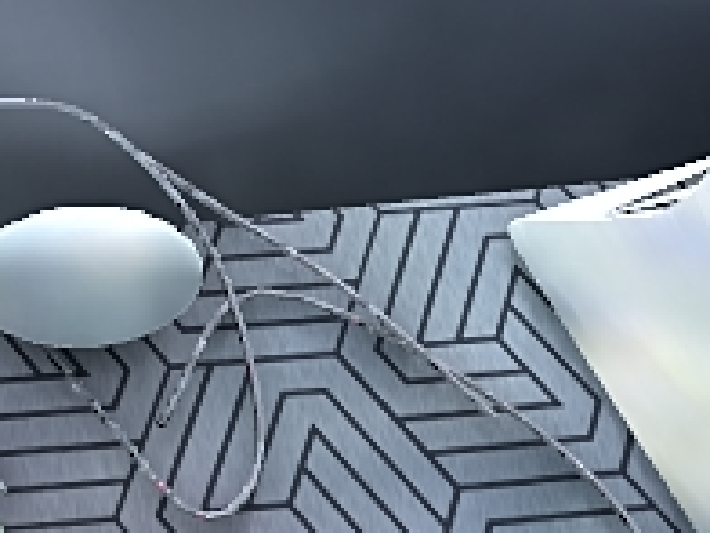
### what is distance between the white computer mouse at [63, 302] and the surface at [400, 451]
12 cm

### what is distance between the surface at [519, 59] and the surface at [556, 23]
2 cm

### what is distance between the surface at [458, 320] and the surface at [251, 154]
30 cm

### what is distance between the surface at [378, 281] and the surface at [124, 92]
32 cm

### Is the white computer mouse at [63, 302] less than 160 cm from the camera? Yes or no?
yes

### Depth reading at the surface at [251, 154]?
121 cm

